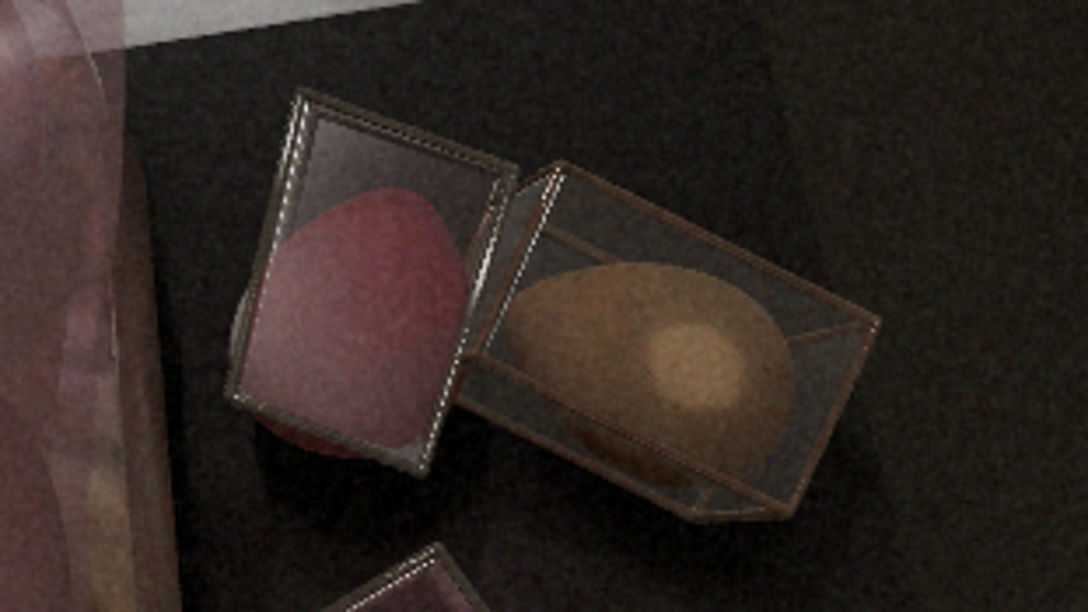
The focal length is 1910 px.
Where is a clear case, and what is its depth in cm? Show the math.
Position in the image: (351, 372)
Endpoints: (321, 454), (408, 126)
Span in pixels = √((408 − 321)² + (454 − 126)²) = 339 px
True span ≈ 6.4 cm
Distance from the camera = focal length × true span / span in pixels = 1910 × 6.4 / 339 = 36.1 cm
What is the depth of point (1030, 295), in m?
1.185
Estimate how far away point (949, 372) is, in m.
1.165
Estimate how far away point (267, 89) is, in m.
0.412
